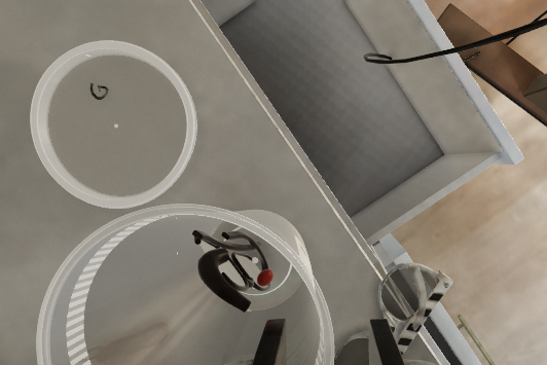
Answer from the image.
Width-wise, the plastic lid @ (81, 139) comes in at 11.8 cm.
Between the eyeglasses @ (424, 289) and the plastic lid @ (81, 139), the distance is 27.0 cm.
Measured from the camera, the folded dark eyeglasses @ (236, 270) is 21.0 cm away.
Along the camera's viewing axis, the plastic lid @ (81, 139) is 27.2 cm out.
